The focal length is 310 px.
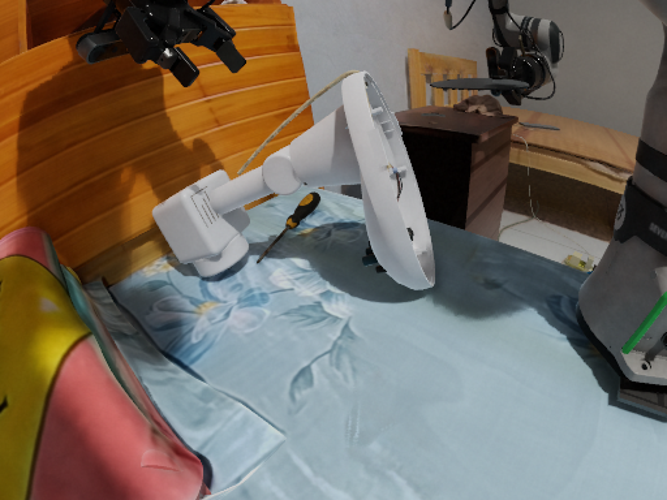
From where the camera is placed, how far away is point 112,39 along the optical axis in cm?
22.7

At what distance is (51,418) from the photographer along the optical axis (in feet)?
0.352

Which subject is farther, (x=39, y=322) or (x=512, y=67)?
(x=512, y=67)

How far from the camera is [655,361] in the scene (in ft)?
0.509

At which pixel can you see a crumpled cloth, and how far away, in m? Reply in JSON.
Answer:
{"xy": [480, 102], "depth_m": 0.778}

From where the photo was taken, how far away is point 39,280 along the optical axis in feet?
0.611

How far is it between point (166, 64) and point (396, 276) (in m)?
0.305

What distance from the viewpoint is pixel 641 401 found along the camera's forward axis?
151mm

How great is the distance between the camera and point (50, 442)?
0.322 feet

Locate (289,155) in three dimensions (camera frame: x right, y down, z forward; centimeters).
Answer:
(-4.6, -9.9, 30.7)

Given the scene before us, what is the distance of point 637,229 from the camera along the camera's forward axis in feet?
0.538

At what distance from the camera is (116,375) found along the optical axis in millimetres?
181

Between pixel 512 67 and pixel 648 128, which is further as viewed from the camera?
pixel 512 67

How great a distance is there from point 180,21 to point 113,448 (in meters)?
0.365

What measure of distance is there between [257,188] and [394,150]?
0.171 meters

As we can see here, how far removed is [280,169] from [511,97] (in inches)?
19.63

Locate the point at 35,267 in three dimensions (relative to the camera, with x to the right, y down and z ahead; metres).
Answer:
(-0.289, 0.017, 0.196)

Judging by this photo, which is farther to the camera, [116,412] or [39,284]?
[39,284]
